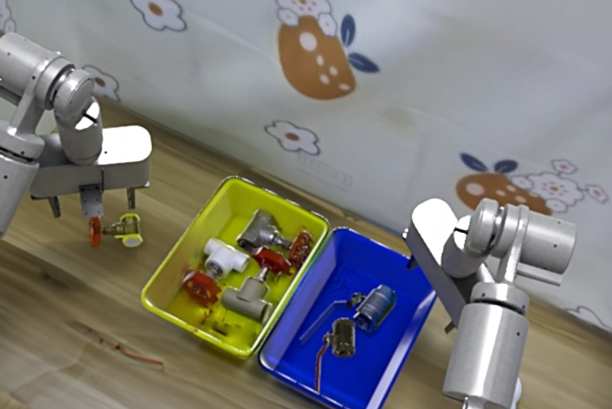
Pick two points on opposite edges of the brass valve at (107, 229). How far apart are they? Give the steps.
True span ≈ 7.3 cm
Endpoints: (88, 230), (138, 229)
Apparent span = √((138 − 88)² + (230 − 229)²) = 50 px
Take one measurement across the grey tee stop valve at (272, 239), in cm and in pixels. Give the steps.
True span ≈ 10.2 cm
Endpoints: (247, 226), (306, 257)
Apparent span = √((306 − 247)² + (257 − 226)²) = 67 px
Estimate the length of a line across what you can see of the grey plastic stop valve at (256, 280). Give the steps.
True span ≈ 10.6 cm
Endpoints: (241, 316), (270, 249)
Apparent span = √((270 − 241)² + (316 − 249)²) = 73 px
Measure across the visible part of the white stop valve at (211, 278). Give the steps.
True span ≈ 9.4 cm
Endpoints: (197, 301), (231, 247)
Apparent span = √((231 − 197)² + (301 − 247)²) = 64 px
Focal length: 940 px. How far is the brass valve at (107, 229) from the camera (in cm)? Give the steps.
Depth = focal length × true span ÷ apparent span = 940 × 7.3 ÷ 50 = 137.2 cm
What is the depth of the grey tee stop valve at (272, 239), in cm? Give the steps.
Depth = focal length × true span ÷ apparent span = 940 × 10.2 ÷ 67 = 143.1 cm
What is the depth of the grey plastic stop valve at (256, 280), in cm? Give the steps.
Depth = focal length × true span ÷ apparent span = 940 × 10.6 ÷ 73 = 136.5 cm
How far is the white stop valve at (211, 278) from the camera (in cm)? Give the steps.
Depth = focal length × true span ÷ apparent span = 940 × 9.4 ÷ 64 = 138.1 cm
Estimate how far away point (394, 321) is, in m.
1.41
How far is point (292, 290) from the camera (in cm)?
132.9
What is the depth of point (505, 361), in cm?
93.6
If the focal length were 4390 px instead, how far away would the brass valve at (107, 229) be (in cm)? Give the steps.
Depth = focal length × true span ÷ apparent span = 4390 × 7.3 ÷ 50 = 640.9 cm
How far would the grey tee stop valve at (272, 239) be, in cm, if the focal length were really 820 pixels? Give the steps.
Depth = focal length × true span ÷ apparent span = 820 × 10.2 ÷ 67 = 124.8 cm
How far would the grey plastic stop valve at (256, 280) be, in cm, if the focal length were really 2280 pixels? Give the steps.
Depth = focal length × true span ÷ apparent span = 2280 × 10.6 ÷ 73 = 331.1 cm
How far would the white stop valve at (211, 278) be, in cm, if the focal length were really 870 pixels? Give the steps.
Depth = focal length × true span ÷ apparent span = 870 × 9.4 ÷ 64 = 127.8 cm
